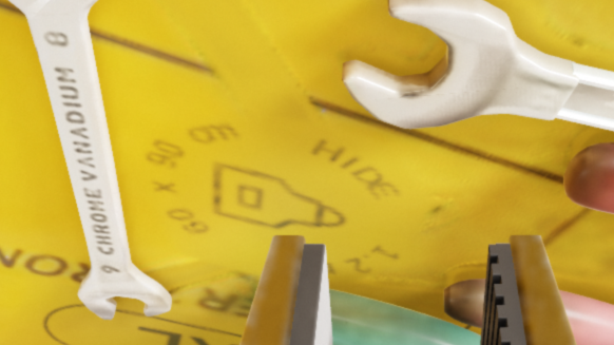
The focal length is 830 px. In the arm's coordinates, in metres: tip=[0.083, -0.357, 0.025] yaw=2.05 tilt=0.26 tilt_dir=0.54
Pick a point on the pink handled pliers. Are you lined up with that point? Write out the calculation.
Pink handled pliers: at (607, 187)
Where the gripper would land: (400, 42)
Error right in the picture ≈ 0.043 m
Error up in the picture ≈ -0.027 m
Picture right, in the arm's axes = (cos(yaw), sin(yaw)) = (cos(2.05), sin(2.05)) = (-0.461, 0.887)
Picture up, in the arm's axes = (-sin(yaw), cos(yaw)) = (-0.887, -0.461)
Move = error right × picture right + error up × picture up = 0.043 × (-0.461, 0.887) + (-0.027) × (-0.887, -0.461) = (0.004, 0.051) m
Goal = tip + move = (0.083, -0.357) + (0.004, 0.051) = (0.087, -0.306) m
Length of the move = √(0.004² + 0.051²) = 0.051 m
Lined up (within 0.02 m)? 0.051 ≥ 0.02, so no
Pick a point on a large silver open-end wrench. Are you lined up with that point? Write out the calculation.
Large silver open-end wrench: at (601, 100)
Where the gripper would land: (400, 42)
Error right in the picture ≈ 0.040 m
Error up in the picture ≈ -0.010 m
Picture right, in the arm's axes = (cos(yaw), sin(yaw)) = (cos(2.05), sin(2.05)) = (-0.461, 0.887)
Picture up, in the arm's axes = (-sin(yaw), cos(yaw)) = (-0.887, -0.461)
Move = error right × picture right + error up × picture up = 0.040 × (-0.461, 0.887) + (-0.010) × (-0.887, -0.461) = (-0.010, 0.040) m
Goal = tip + move = (0.083, -0.357) + (-0.010, 0.040) = (0.073, -0.317) m
Length of the move = √((-0.010)² + 0.040²) = 0.041 m
Lined up (within 0.02 m)? 0.041 ≥ 0.02, so no
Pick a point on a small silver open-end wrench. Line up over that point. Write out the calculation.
Small silver open-end wrench: at (77, 91)
Where the gripper would land: (400, 42)
Error right in the picture ≈ -0.061 m
Error up in the picture ≈ -0.007 m
Picture right, in the arm's axes = (cos(yaw), sin(yaw)) = (cos(2.05), sin(2.05)) = (-0.461, 0.887)
Picture up, in the arm's axes = (-sin(yaw), cos(yaw)) = (-0.887, -0.461)
Move = error right × picture right + error up × picture up = -0.061 × (-0.461, 0.887) + (-0.007) × (-0.887, -0.461) = (0.034, -0.051) m
Goal = tip + move = (0.083, -0.357) + (0.034, -0.051) = (0.117, -0.408) m
Length of the move = √(0.034² + (-0.051)²) = 0.061 m
Lined up before the move (within 0.02 m)? 0.061 ≥ 0.02, so no
